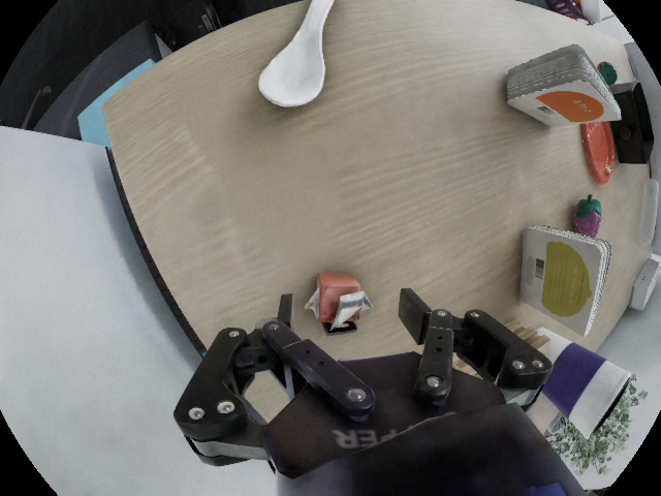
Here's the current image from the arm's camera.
The Euclidean distance from the white spoon at (293, 86) to the white book at (559, 258) measures 27.6 cm.
Of the red-orange plate at (600, 153) and the white spoon at (293, 86), the shallower in depth is the white spoon.
In the real scene, the red-orange plate at (600, 153) and the small red box at (345, 302) are separated by 45.8 cm, point to point.
Looking through the camera, the spot at (158, 396) is about 18.2 cm away.
Relative to the camera, the small red box at (345, 302) sits at a depth of 16.5 cm.
The scene depth at the white book at (559, 258) is 17.1 cm.
The spot at (92, 248) has a depth from the camera of 17.0 cm.
The camera sees the spot at (231, 71) at a depth of 15.2 cm.
